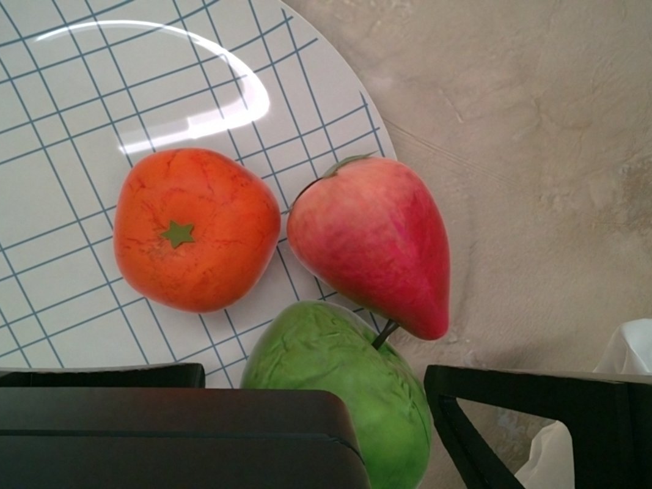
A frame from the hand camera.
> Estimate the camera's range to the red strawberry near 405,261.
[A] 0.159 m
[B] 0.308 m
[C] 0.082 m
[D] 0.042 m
[C]
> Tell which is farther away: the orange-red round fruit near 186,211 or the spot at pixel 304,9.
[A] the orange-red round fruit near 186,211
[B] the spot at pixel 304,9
[B]
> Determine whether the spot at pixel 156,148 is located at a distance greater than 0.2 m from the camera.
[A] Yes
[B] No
[B]
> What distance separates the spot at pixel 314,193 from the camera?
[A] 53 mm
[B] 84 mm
[B]
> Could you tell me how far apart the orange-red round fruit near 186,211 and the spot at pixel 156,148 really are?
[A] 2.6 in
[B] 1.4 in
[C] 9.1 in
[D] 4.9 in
[A]
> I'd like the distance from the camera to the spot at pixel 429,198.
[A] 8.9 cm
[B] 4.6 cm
[A]
